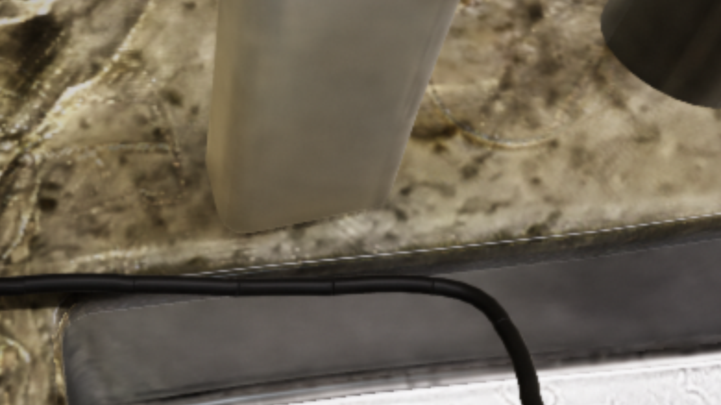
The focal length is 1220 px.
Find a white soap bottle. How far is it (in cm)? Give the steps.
Position in the image: (298, 67)
Edges: (216, 30), (441, 46)
Size in the image = sqrt((441 - 216)**2 + (46 - 30)**2) = 226 px
Real size ~ 6.4 cm
Distance from the camera = focal length * real size / size in the image = 1220 * 6.4 / 226 = 34.5 cm
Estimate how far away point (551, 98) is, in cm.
46.0
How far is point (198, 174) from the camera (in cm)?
44.0
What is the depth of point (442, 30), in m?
0.34
